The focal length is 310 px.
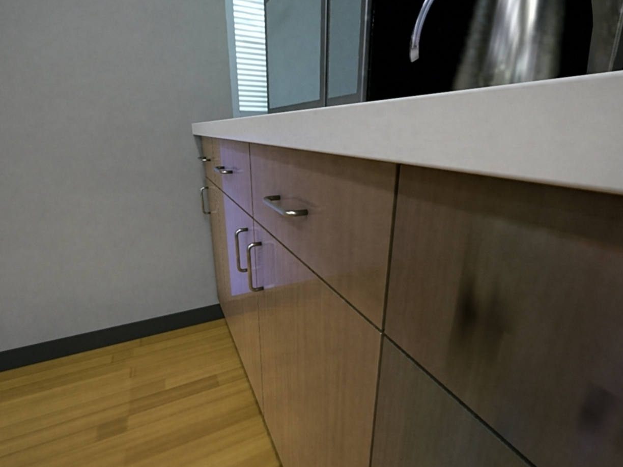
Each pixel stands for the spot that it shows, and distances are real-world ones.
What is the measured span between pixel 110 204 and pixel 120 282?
31.2 cm

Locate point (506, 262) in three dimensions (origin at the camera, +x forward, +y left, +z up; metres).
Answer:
(0.172, -0.107, -0.016)

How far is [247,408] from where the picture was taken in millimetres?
981

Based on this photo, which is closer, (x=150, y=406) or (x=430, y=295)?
(x=430, y=295)

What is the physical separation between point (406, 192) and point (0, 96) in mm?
1263

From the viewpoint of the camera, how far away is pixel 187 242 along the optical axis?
4.197 feet

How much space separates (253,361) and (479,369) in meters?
0.76

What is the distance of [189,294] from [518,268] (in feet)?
4.48

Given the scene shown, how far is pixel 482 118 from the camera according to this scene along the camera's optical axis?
0.467ft

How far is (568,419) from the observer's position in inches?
6.09

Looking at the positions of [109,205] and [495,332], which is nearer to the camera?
[495,332]

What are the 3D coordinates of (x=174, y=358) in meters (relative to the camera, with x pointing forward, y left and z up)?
(1.187, 0.524, -0.480)

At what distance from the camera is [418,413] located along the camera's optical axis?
256 mm

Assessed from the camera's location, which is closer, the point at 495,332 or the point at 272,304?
the point at 495,332

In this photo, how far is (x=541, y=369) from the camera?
0.16 meters

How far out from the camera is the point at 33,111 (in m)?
0.96

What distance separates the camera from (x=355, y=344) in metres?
0.34

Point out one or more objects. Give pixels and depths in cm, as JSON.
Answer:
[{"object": "low door", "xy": [210, 187], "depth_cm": 115.0}, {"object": "drawer", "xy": [226, 161], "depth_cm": 81.9}]
